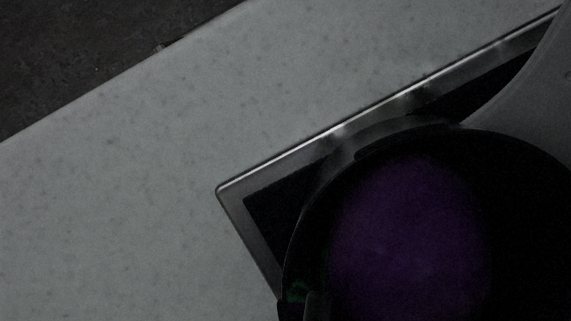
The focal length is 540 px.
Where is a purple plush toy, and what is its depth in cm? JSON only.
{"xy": [404, 295], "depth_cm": 20.7}
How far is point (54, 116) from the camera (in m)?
0.258
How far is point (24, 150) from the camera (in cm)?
26.2
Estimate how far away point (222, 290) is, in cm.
27.9
